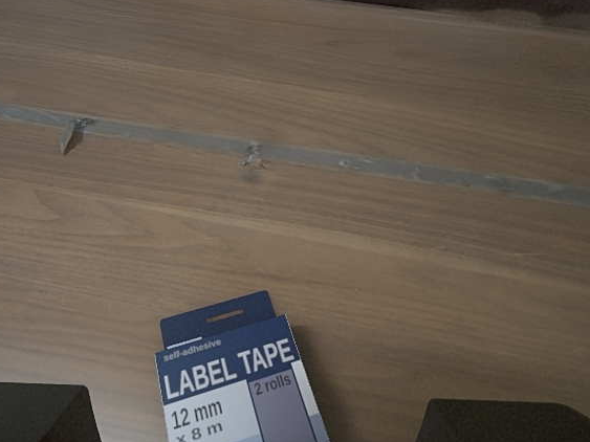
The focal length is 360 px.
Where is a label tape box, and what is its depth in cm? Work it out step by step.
Pixel: (236, 357)
Endpoints: (164, 414), (305, 374)
Span in the image = sqrt((305 - 164)^2 + (414 - 374)^2) = 147 px
True span: about 7.7 cm
Depth = focal length * true span / span in the image = 360 * 7.7 / 147 = 18.9 cm
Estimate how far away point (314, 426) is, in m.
0.184
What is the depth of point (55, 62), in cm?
38.5
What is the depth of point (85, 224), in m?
0.284
